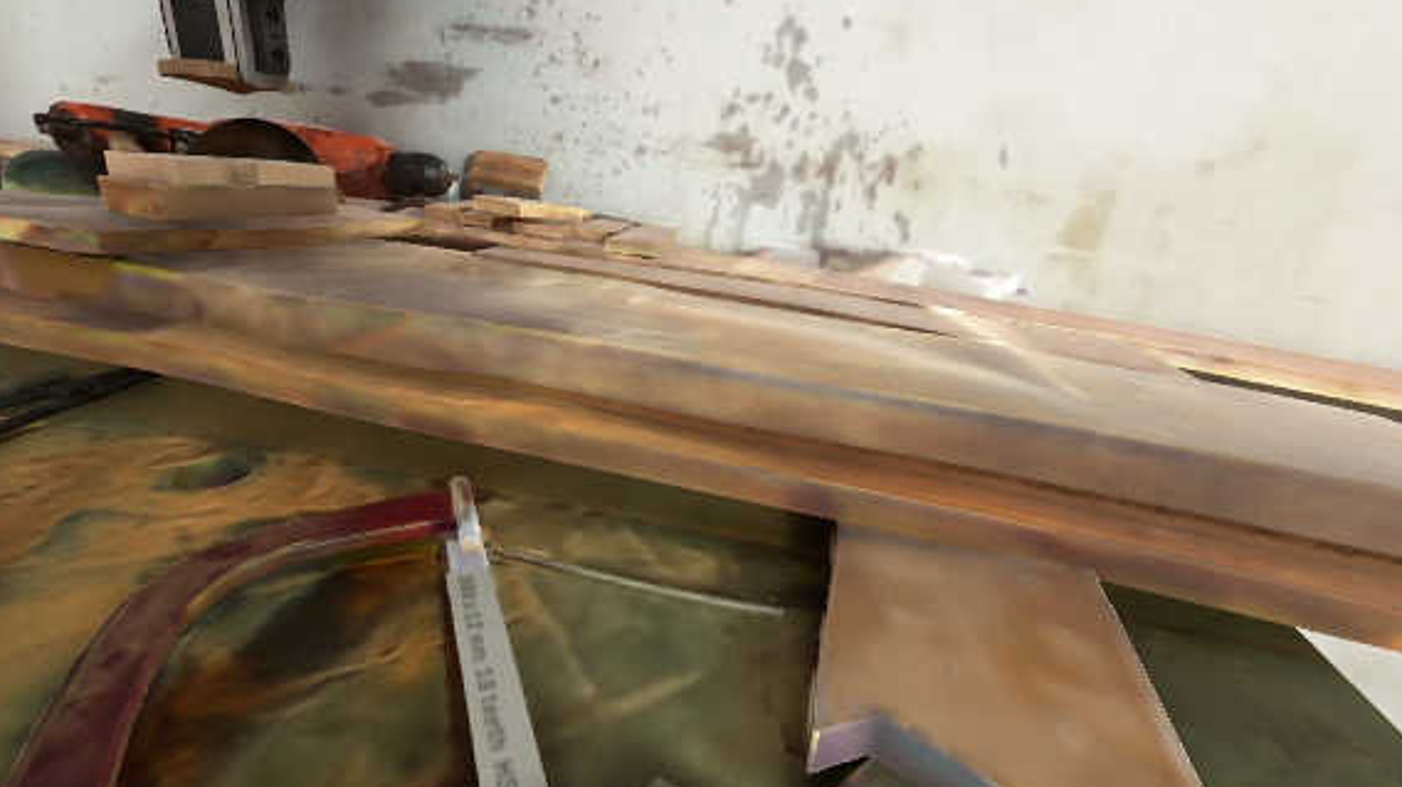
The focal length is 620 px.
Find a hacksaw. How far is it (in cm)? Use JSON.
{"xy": [102, 696], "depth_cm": 14.2}
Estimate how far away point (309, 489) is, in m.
0.246
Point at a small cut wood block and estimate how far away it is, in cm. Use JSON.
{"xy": [198, 72], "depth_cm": 28.2}
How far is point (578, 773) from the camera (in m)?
0.142
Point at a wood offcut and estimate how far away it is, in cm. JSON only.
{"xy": [529, 171], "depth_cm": 57.1}
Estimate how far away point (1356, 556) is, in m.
0.216
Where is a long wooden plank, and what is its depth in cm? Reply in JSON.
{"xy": [1279, 366], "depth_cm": 41.4}
